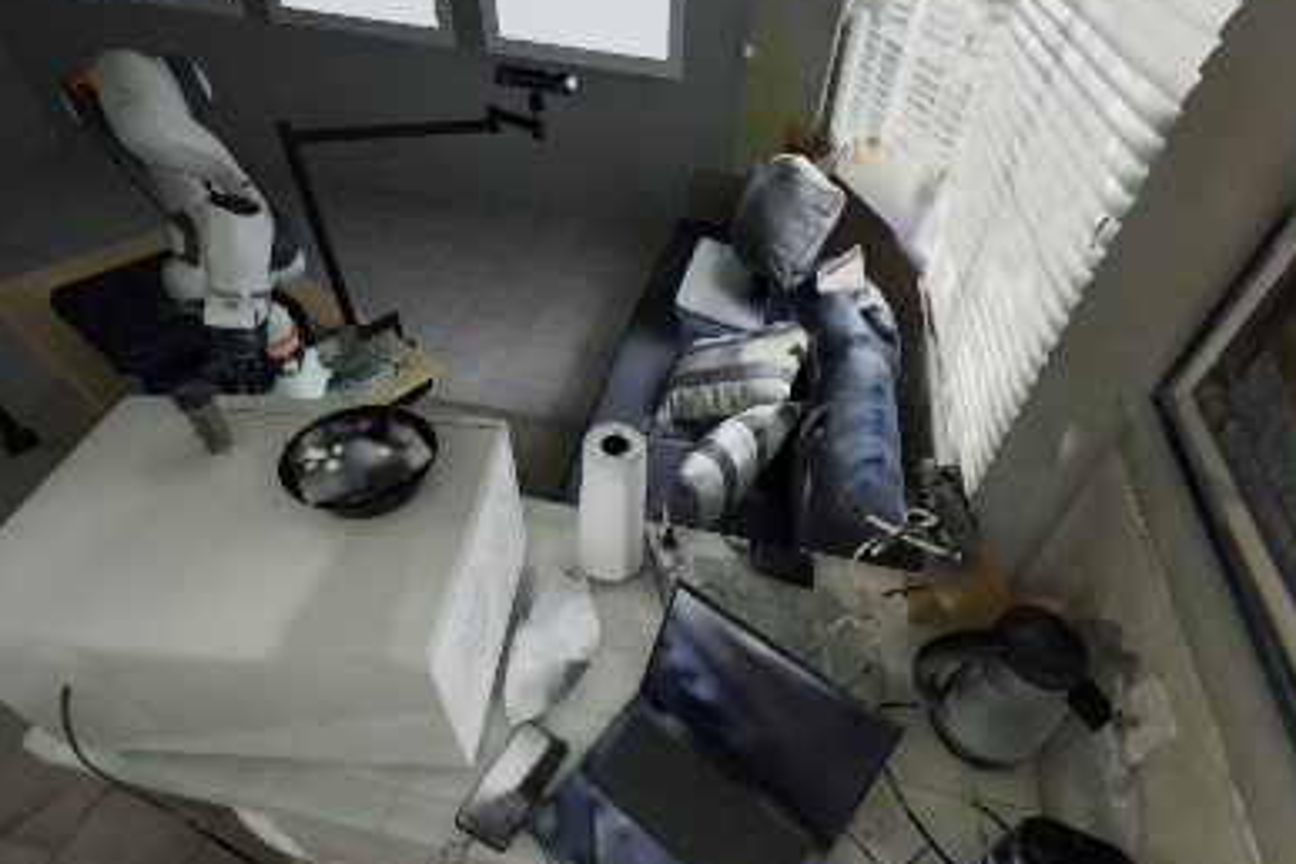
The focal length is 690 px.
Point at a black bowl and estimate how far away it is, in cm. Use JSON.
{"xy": [353, 507], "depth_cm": 77.2}
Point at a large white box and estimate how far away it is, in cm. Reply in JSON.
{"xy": [132, 577], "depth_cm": 74.9}
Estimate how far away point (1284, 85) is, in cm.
74.1
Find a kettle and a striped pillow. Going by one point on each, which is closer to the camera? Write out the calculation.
Kettle: pixel (1013, 658), depth ≈ 84.2 cm
Striped pillow: pixel (694, 477), depth ≈ 146.0 cm
Compare the depths: 84.2 < 146.0
Closer: kettle
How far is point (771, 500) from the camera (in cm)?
196.3
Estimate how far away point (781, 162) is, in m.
2.16
